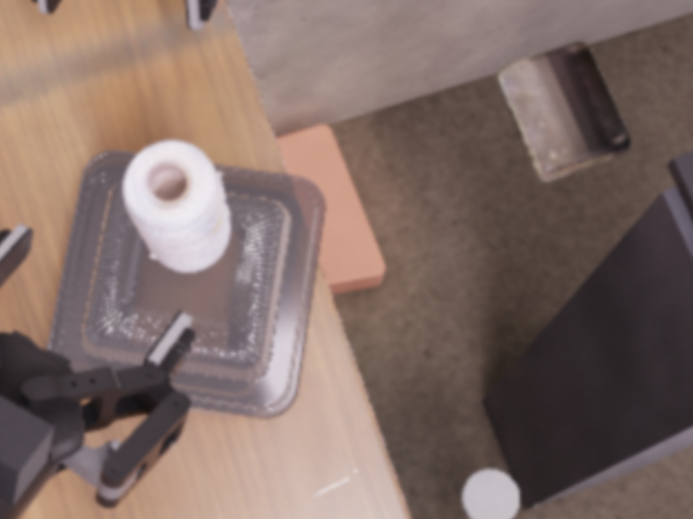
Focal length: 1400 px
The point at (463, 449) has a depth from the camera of 1.74 metres.
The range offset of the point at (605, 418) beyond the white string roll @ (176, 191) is 0.47 metres.
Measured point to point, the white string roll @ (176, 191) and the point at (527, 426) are 0.86 metres apart.
